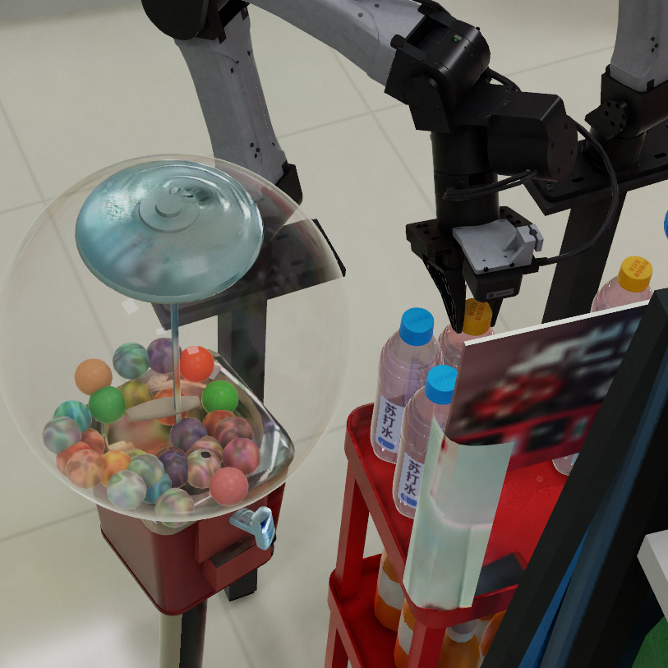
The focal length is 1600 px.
estimated depth of the gumball machine at <185, 356> (metres) ... 1.13
estimated depth of the surface at <487, 647> (metres) ... 1.69
estimated depth of the surface at <427, 391> (metres) ... 1.43
estimated depth of the surface at <662, 57> (metres) ... 1.71
estimated depth of the surface at <510, 238> (metres) ... 1.38
estimated depth of the surface at <599, 597> (metres) ... 1.33
the surface at <425, 256> depth from viewpoint (metres) ... 1.43
